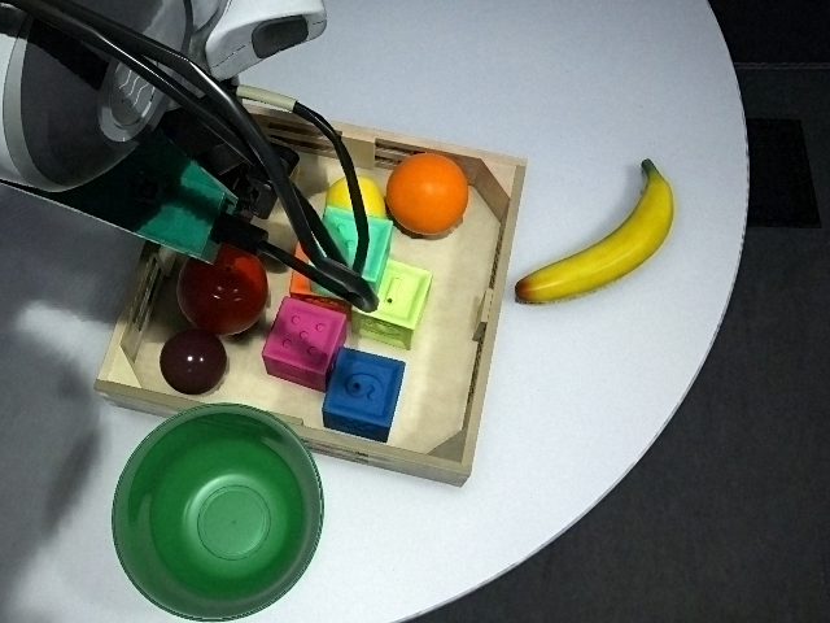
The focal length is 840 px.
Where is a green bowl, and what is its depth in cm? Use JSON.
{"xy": [197, 495], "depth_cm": 67.9}
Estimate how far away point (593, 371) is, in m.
0.714
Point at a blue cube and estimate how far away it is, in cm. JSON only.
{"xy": [365, 401], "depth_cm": 65.3}
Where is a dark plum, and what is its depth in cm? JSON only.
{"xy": [187, 365], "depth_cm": 66.7}
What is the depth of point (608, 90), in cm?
81.5
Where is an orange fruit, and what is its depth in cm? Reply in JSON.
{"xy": [420, 197], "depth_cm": 70.1}
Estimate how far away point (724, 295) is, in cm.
73.7
